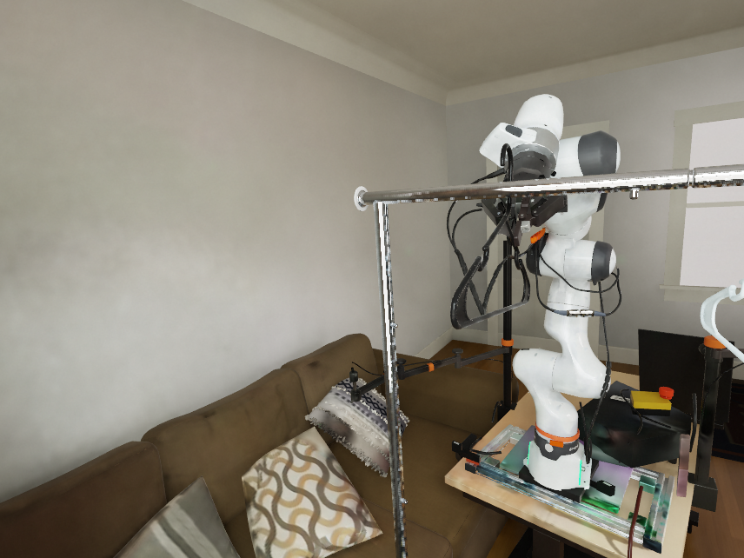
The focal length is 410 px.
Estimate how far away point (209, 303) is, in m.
1.974
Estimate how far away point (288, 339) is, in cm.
244.7
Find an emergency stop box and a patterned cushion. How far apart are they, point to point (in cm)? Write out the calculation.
Emergency stop box: at (654, 402), depth ~ 132.1 cm
Patterned cushion: at (325, 512), depth ~ 143.5 cm
Offset across the image ~ 116.0 cm
Depth offset = 143.5 - 132.1 = 11.4 cm
Straight-line distance = sqrt(offset across the image**2 + depth offset**2) = sqrt(116.0**2 + 11.4**2) = 116.6 cm
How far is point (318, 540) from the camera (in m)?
1.358
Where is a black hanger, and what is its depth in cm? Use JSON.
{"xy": [459, 302], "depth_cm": 43.6}
